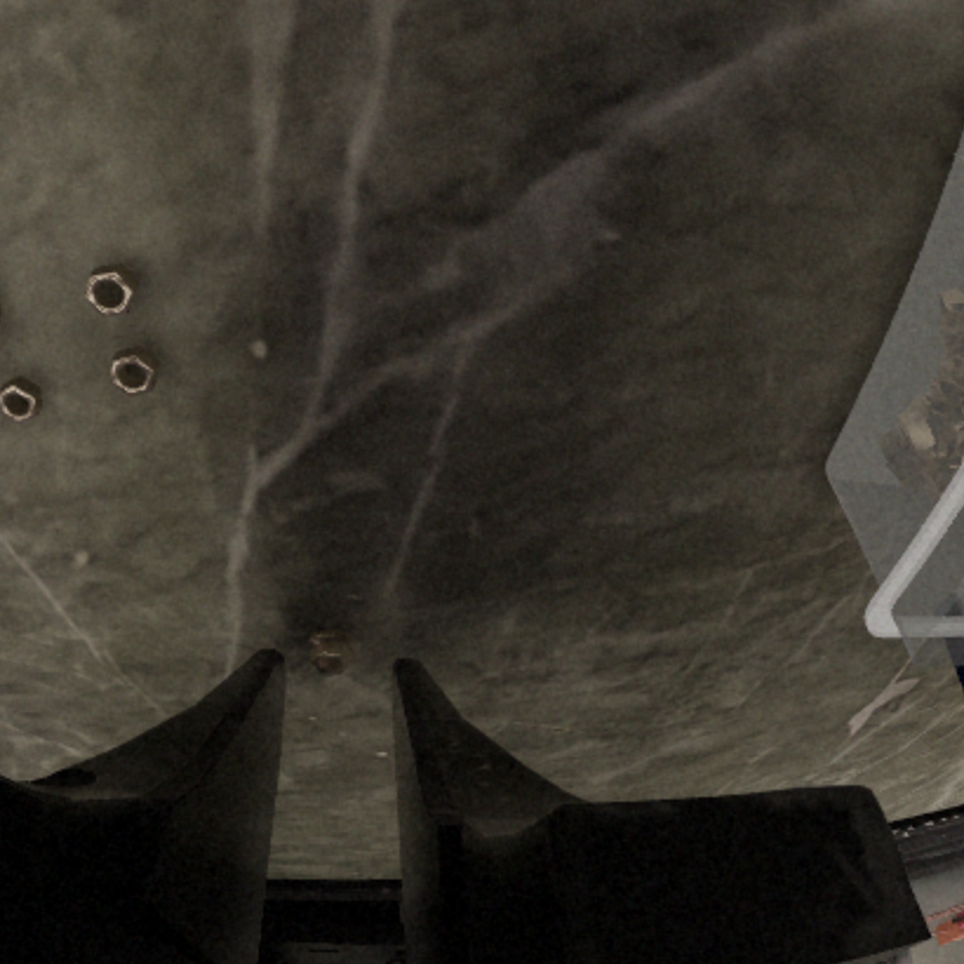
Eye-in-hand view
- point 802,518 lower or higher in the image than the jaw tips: higher
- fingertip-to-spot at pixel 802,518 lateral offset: 90 mm right
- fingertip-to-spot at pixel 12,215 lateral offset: 43 mm left
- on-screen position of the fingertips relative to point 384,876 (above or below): above
